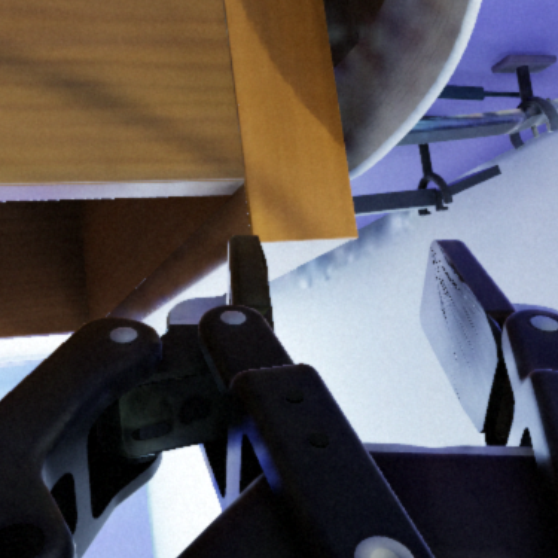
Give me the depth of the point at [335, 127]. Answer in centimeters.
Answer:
21.9 centimeters
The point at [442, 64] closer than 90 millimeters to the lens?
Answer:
no
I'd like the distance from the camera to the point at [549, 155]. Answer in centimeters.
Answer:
157.4 centimeters
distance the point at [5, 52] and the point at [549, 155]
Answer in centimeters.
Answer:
153.7 centimeters
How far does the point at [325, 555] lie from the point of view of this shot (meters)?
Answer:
0.073 meters
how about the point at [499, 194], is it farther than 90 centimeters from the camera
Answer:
yes
